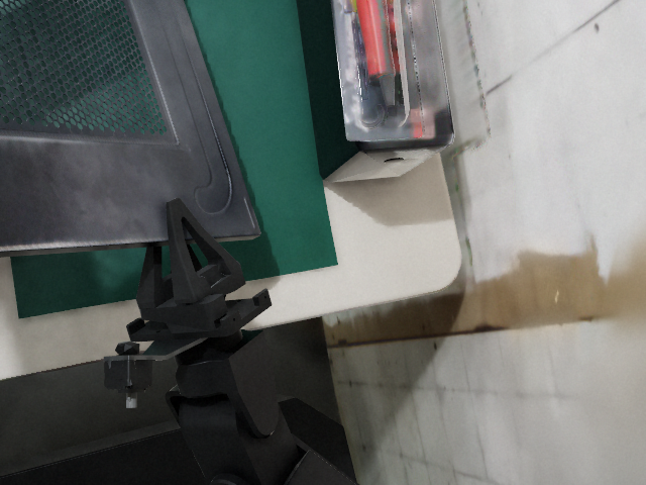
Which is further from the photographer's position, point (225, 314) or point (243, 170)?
point (243, 170)

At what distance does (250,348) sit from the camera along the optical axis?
2.311ft

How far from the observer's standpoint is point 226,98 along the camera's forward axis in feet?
2.912

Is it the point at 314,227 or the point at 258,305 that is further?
the point at 314,227

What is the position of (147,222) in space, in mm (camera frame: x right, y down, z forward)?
(-130, -15, 668)

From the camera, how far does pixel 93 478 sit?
51.37 inches

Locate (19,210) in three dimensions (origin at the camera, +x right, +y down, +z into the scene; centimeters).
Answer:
(-19.2, -2.0, 56.9)

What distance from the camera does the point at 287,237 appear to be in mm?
883

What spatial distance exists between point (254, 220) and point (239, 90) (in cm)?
17.1

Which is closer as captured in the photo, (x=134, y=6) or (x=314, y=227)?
(x=134, y=6)

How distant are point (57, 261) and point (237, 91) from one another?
240 millimetres

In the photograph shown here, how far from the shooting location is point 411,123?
771mm

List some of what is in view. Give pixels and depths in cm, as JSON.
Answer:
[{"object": "black vented panel", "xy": [41, 168], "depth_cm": 59.9}]

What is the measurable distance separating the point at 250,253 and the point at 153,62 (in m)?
0.216

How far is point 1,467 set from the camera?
4.692 ft

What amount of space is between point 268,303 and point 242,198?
0.117 metres

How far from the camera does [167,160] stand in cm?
71.4

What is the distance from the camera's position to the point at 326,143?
0.853 metres
